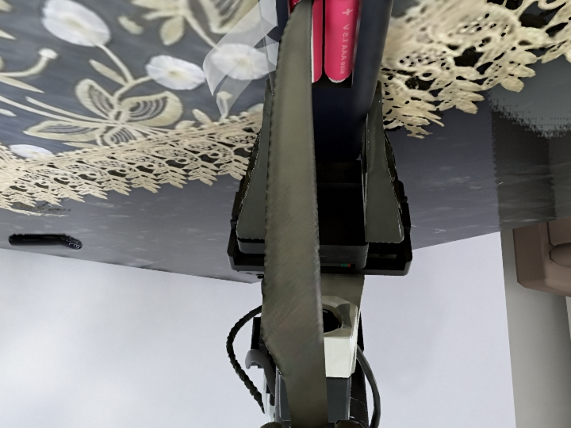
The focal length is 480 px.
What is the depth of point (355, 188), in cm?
27.9
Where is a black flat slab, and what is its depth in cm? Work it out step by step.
Pixel: (28, 245)
Edge pixels: (11, 244), (78, 244)
Span in the image = 78 − 11 = 67 px
Physical span ≈ 7.6 cm
Distance from the camera = focal length × physical span ÷ span in the image = 480 × 7.6 ÷ 67 = 54.4 cm
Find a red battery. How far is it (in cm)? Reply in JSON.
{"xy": [334, 58], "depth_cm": 16.8}
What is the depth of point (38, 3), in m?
0.180
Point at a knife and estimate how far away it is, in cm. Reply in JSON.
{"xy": [296, 238], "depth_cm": 11.2}
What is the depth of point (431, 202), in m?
0.390
